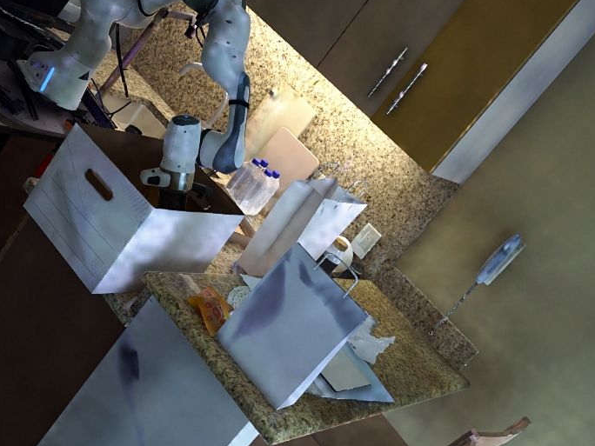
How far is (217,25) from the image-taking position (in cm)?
197.9

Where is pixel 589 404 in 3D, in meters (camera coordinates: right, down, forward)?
(0.901, 0.561, 2.430)

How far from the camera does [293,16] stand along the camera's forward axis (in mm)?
2694

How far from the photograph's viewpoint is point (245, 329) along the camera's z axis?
171.5 cm

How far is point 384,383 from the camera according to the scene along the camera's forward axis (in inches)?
84.75

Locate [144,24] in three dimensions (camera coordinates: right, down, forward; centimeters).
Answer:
(-44.1, -57.3, 227.5)

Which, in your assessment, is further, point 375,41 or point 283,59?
point 283,59

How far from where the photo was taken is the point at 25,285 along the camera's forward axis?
2.042 meters

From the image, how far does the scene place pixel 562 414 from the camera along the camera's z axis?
2468 mm

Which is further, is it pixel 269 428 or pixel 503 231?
pixel 503 231

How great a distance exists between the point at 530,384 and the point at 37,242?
1.574 meters

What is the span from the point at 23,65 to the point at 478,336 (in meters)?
1.666

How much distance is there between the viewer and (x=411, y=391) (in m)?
2.231

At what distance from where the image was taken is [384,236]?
279.0 cm

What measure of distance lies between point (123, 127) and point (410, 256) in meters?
1.295

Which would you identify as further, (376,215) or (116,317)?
(376,215)

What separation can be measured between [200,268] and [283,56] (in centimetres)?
125.0
